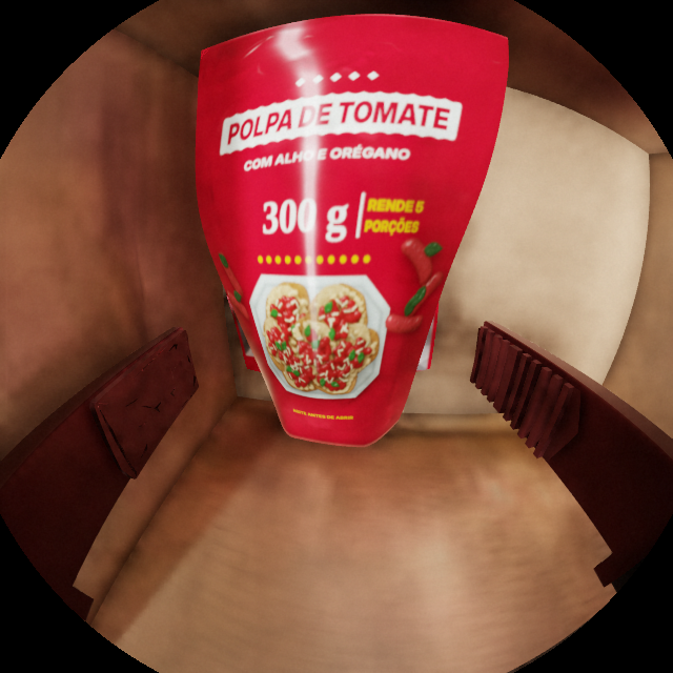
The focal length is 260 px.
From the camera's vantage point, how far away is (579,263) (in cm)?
9.5

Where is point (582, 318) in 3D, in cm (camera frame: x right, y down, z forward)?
(14.4, -1.1, 10.6)

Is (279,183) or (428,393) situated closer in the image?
(279,183)

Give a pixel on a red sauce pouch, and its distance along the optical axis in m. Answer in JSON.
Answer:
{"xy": [345, 213], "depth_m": 0.068}

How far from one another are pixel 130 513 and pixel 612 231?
0.883 ft

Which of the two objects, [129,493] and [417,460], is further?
[417,460]

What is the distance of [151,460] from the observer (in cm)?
7.8

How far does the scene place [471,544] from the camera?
0.222ft

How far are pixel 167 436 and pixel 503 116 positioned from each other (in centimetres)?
21.1

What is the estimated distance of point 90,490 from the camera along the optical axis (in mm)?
28

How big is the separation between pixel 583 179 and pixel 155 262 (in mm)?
205

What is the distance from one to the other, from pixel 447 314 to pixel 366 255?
0.217 feet

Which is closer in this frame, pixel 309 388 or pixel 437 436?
pixel 309 388

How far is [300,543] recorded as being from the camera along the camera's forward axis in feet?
0.24

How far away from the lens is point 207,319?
0.12m

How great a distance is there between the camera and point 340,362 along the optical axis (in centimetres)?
9.1

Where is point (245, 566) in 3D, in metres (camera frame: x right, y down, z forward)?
(-0.032, 0.080, 0.063)

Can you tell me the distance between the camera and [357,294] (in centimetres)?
7.9
